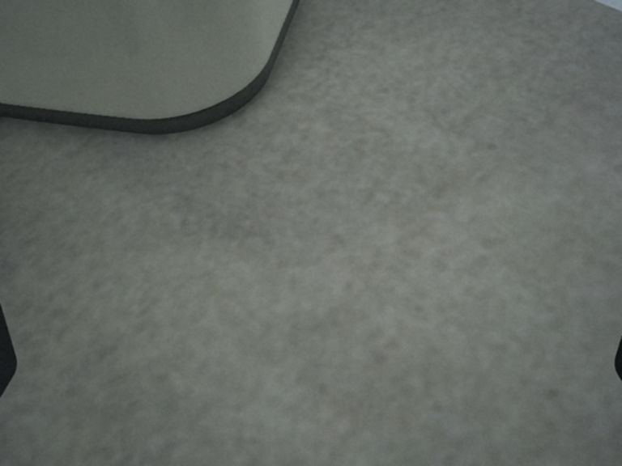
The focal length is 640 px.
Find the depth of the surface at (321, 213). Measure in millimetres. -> 255 mm
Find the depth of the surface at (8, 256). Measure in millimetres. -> 254 mm
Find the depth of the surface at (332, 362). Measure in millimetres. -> 219 mm
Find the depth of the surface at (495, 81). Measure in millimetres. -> 289 mm
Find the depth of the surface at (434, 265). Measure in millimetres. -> 237 mm
